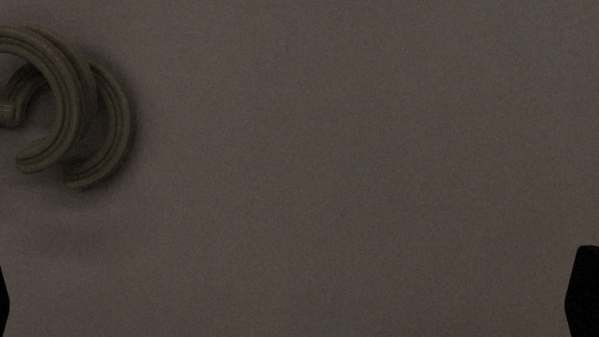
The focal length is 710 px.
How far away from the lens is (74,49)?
31.2 centimetres

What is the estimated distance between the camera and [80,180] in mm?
333

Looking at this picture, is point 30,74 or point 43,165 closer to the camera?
point 43,165

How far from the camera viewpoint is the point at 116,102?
0.33 meters

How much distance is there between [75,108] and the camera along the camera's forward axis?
29.8 centimetres

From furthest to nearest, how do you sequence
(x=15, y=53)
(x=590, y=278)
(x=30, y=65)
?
(x=30, y=65)
(x=15, y=53)
(x=590, y=278)

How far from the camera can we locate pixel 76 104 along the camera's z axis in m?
0.30

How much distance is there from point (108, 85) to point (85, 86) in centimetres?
1.6

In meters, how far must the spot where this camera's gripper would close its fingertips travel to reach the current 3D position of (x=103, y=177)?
0.23

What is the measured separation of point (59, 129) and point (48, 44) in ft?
0.12

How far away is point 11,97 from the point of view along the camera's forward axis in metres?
0.33

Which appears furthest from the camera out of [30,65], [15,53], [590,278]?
[30,65]

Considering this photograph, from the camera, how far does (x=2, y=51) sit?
294mm

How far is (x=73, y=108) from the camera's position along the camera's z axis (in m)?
0.30

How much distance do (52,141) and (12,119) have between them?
0.04 m

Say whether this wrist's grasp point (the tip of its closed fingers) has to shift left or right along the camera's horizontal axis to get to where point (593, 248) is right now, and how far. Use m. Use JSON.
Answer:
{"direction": "right", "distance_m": 0.051}

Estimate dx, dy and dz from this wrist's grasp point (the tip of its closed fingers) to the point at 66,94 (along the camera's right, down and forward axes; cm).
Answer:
(-9.6, -5.0, 17.3)

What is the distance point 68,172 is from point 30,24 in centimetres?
6.9

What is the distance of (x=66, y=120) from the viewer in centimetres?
30.0

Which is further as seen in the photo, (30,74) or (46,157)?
(30,74)

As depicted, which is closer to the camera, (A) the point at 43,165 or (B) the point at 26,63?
(A) the point at 43,165

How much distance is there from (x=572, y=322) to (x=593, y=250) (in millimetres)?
15

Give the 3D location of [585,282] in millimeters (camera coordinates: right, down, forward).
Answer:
(48, 19, 118)

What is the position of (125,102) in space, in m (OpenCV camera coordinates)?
(-0.081, -0.031, 0.328)

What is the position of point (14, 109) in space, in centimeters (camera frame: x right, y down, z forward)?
(-13.3, -2.8, 33.0)
